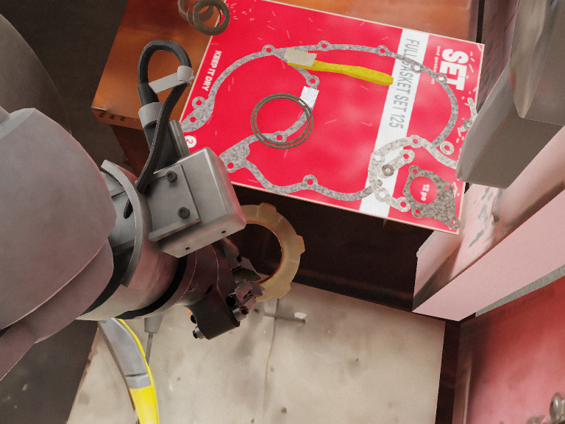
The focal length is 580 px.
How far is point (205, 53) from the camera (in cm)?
63.3
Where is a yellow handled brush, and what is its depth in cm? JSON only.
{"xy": [294, 60], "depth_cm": 62.0}
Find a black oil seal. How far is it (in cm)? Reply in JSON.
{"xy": [226, 12], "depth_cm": 63.6}
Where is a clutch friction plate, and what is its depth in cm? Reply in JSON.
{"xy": [281, 229], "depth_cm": 53.3}
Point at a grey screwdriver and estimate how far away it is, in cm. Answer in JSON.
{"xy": [152, 324], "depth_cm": 59.4}
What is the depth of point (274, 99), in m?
0.61
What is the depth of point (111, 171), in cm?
27.9
